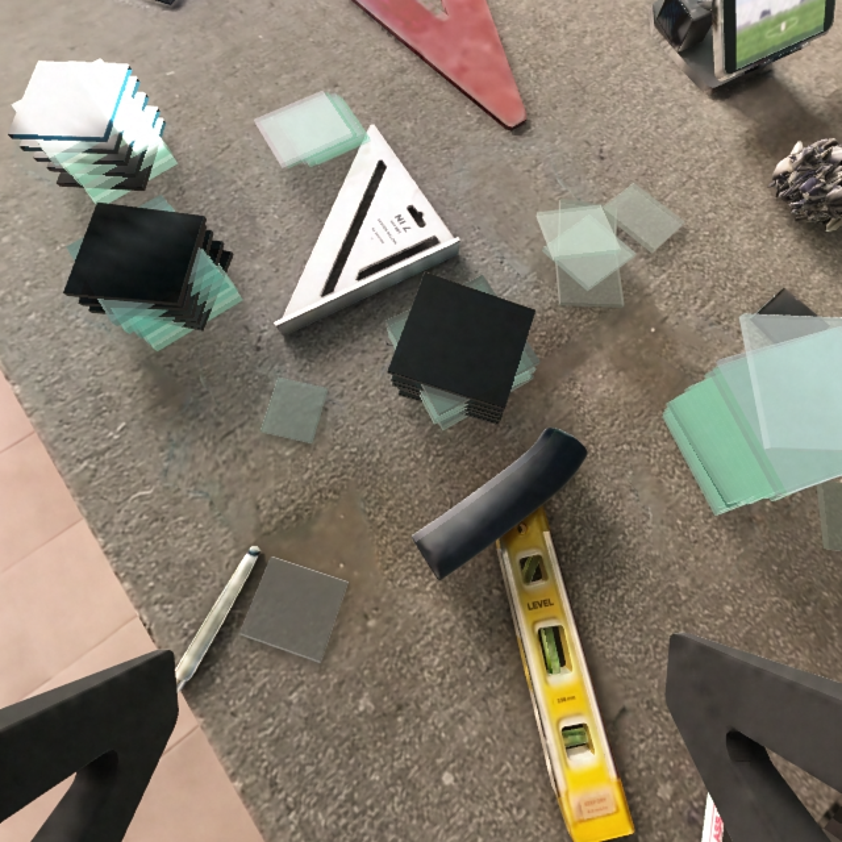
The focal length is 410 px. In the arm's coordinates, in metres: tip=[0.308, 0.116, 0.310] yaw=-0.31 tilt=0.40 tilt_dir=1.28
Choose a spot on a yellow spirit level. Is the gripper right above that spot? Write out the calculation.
Yellow spirit level: pixel (599, 809)
Going straight down, the gripper lands at: (423, 567)
Error right in the picture ≈ 0.120 m
Error up in the picture ≈ -0.155 m
Picture right, in the arm's axes = (cos(yaw), sin(yaw)) = (cos(-0.31), sin(-0.31)) = (0.952, -0.305)
Picture up, in the arm's axes = (-sin(yaw), cos(yaw)) = (0.305, 0.952)
Move = error right * picture right + error up * picture up = 0.120 * (0.952, -0.305) + (-0.155) * (0.305, 0.952) = (0.067, -0.184) m
Goal = tip + move = (0.308, 0.116) + (0.067, -0.184) = (0.375, -0.068) m
Length of the move = sqrt(0.067^2 + (-0.184)^2) = 0.196 m
Lined up (within 0.02 m)? 0.196 >= 0.02, so no
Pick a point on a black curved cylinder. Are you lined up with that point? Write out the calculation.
Black curved cylinder: pixel (512, 492)
Going straight down, the gripper lands at: (423, 567)
Error right in the picture ≈ 0.065 m
Error up in the picture ≈ 0.056 m
Picture right, in the arm's axes = (cos(yaw), sin(yaw)) = (cos(-0.31), sin(-0.31)) = (0.952, -0.305)
Picture up, in the arm's axes = (-sin(yaw), cos(yaw)) = (0.305, 0.952)
Move = error right * picture right + error up * picture up = 0.065 * (0.952, -0.305) + 0.056 * (0.305, 0.952) = (0.079, 0.033) m
Goal = tip + move = (0.308, 0.116) + (0.079, 0.033) = (0.387, 0.149) m
Length of the move = sqrt(0.079^2 + 0.033^2) = 0.086 m
Lined up (within 0.02 m)? 0.086 >= 0.02, so no
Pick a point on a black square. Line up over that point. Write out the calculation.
Black square: pixel (126, 237)
Going straight down, the gripper lands at: (423, 567)
Error right in the picture ≈ -0.256 m
Error up in the picture ≈ 0.270 m
Picture right, in the arm's axes = (cos(yaw), sin(yaw)) = (cos(-0.31), sin(-0.31)) = (0.952, -0.305)
Picture up, in the arm's axes = (-sin(yaw), cos(yaw)) = (0.305, 0.952)
Move = error right * picture right + error up * picture up = -0.256 * (0.952, -0.305) + 0.270 * (0.305, 0.952) = (-0.161, 0.335) m
Goal = tip + move = (0.308, 0.116) + (-0.161, 0.335) = (0.147, 0.451) m
Length of the move = sqrt((-0.161)^2 + 0.335^2) = 0.372 m
Lined up already (within 0.02 m)? 0.372 >= 0.02, so no
